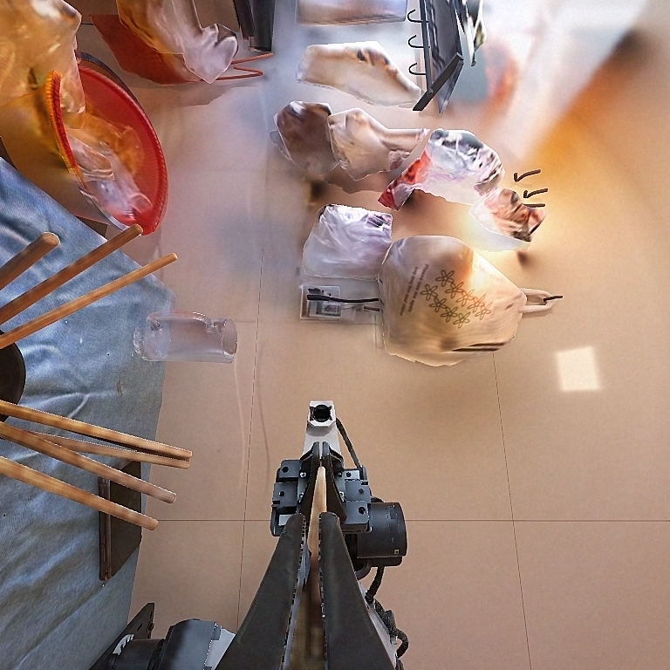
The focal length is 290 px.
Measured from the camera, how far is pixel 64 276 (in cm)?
17.2

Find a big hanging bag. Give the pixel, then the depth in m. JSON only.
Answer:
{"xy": [420, 275], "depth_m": 0.583}

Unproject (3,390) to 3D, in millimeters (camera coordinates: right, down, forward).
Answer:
(-239, 40, 209)

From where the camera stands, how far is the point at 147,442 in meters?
0.224

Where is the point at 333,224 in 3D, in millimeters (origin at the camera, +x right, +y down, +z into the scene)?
(-3, -250, 656)

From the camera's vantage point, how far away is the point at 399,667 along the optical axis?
1.397ft

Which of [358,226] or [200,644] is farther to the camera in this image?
[358,226]

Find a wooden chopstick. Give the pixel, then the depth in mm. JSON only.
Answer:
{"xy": [32, 324], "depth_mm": 196}

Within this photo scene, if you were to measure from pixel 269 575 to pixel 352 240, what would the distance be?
64.7 centimetres

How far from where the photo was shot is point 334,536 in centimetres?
7.5

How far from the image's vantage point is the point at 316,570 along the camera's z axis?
0.263 ft

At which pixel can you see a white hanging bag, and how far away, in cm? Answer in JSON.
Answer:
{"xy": [336, 242], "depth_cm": 67.1}

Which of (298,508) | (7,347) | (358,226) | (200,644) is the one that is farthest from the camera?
(358,226)

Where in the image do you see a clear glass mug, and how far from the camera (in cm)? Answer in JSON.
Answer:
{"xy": [188, 340], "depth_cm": 49.2}

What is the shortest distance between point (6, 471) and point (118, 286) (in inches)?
4.95

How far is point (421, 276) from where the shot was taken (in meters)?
0.584

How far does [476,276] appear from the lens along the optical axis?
58.2cm

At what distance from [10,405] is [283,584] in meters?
0.248

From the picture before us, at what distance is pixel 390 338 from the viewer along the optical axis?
70.3 centimetres

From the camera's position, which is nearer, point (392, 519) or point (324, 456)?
point (324, 456)

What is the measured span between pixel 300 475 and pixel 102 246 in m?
0.254
